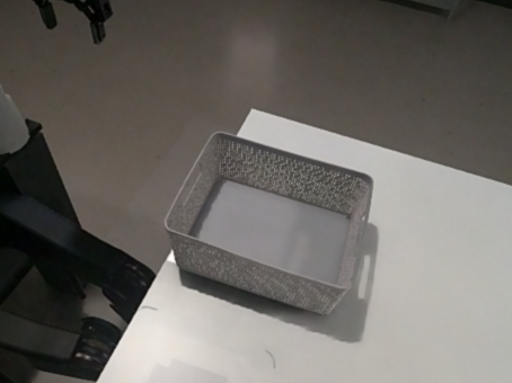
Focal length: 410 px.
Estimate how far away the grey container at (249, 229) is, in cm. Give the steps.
Physical size ≈ 29.9 cm
Edge pixels: (247, 290), (289, 151)
Size in the image = √((289 − 247)² + (290 − 151)²) = 145 px
Distance = focal length × physical size ÷ size in the image = 410 × 29.9 ÷ 145 = 84.5 cm
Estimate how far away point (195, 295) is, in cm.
77.2
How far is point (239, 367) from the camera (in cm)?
70.1
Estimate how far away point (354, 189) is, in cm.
84.8
